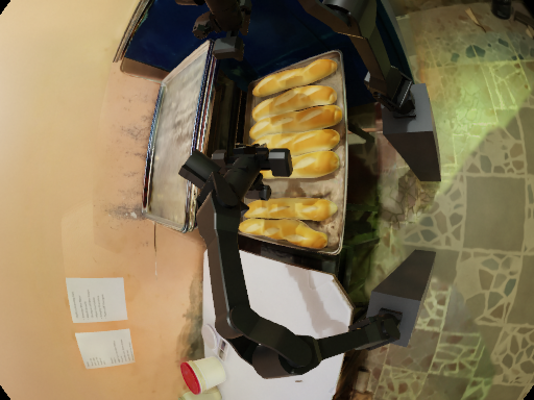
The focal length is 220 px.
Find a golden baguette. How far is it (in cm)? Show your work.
Location: (272, 208)
Endpoints: (290, 197), (290, 218)
Apparent size = 218 - 197 = 21 px
Real size ≈ 6.3 cm
Distance = focal length × real size / apparent size = 220 × 6.3 / 21 = 66.0 cm
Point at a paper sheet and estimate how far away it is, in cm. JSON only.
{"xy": [88, 291], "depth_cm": 69.7}
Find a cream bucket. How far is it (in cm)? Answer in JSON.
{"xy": [207, 373], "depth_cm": 88.5}
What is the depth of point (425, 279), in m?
0.576
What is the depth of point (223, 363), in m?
0.972
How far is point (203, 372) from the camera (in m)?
0.881
